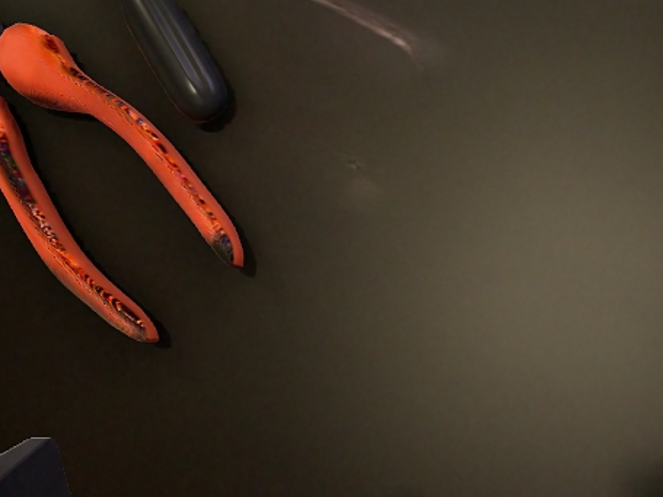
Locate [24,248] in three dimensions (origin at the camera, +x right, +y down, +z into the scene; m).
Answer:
(-0.101, 0.000, 0.321)

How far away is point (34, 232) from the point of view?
0.983 feet

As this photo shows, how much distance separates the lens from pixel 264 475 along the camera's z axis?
284mm

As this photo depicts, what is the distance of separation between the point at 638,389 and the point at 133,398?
0.507 feet

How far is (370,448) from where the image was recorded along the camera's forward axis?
0.275 metres

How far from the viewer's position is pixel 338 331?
0.283 metres

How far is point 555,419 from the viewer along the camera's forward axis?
0.260 meters

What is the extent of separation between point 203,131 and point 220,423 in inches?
3.64

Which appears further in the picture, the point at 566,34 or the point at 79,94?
the point at 79,94

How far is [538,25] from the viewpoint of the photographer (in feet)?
0.913

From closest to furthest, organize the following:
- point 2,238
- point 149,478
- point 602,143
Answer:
point 602,143 → point 149,478 → point 2,238

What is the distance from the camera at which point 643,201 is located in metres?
0.261

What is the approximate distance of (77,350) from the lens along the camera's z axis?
1.015ft

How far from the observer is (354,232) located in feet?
0.940

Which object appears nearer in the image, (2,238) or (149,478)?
(149,478)

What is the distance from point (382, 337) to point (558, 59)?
0.320 feet

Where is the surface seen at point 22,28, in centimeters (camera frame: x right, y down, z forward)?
(-9.9, -7.1, 31.6)

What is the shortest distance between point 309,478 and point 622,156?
5.18 inches

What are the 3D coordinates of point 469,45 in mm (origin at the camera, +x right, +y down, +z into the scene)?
(42, -61, 284)

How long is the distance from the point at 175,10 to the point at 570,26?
122 millimetres

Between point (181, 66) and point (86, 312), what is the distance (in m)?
0.085

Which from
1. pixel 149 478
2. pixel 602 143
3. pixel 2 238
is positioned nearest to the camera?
pixel 602 143

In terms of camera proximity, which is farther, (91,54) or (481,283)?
(91,54)
